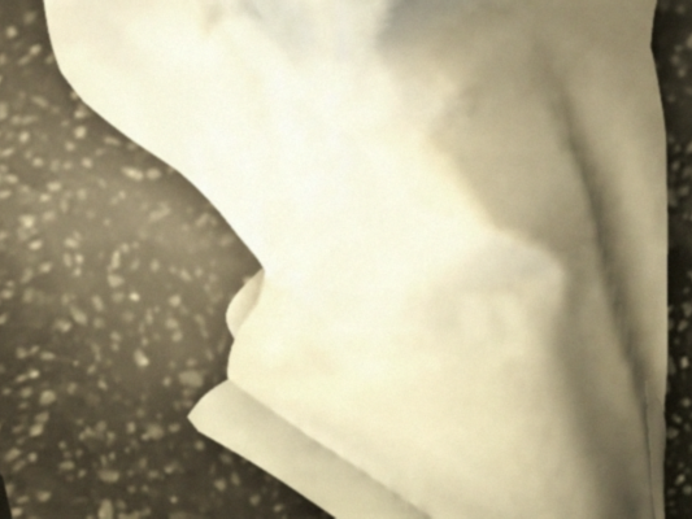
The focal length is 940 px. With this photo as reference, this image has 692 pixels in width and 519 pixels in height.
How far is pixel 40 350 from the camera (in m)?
0.16

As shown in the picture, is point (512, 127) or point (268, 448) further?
point (268, 448)

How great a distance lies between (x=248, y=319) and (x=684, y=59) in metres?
0.08

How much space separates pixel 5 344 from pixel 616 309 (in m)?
0.10

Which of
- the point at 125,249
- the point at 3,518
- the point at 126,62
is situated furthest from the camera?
the point at 125,249

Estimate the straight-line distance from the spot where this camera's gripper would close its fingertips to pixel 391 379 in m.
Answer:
0.02

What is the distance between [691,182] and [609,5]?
0.04m

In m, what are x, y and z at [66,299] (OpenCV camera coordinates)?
(-0.047, 0.007, 0.158)

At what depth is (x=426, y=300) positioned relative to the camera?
0.12 metres

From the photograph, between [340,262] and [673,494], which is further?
[673,494]

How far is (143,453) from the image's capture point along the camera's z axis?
0.16 m

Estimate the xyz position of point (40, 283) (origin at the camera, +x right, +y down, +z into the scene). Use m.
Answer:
(-0.051, 0.004, 0.157)

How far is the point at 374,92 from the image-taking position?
110 mm

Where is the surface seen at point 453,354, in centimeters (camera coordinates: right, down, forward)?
(1.4, 1.2, 12.2)

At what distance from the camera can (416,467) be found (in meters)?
0.12

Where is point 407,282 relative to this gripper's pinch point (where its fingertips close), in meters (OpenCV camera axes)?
(-0.001, -0.021, 0.009)

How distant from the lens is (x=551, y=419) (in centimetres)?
12.2

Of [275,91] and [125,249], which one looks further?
[125,249]

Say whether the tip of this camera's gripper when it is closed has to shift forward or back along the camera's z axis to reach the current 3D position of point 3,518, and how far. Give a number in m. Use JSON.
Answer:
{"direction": "back", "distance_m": 0.017}

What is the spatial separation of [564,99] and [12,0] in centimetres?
9.0

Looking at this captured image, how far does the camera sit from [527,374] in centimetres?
12.2

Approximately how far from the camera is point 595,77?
136 mm

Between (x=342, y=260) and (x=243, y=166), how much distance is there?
0.93 inches

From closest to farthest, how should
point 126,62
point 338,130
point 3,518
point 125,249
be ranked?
point 3,518
point 338,130
point 126,62
point 125,249

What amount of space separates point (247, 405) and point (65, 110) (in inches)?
2.24

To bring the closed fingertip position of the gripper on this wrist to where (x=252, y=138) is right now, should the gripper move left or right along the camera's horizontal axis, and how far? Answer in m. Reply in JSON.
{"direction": "left", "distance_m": 0.022}

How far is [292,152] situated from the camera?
124 mm
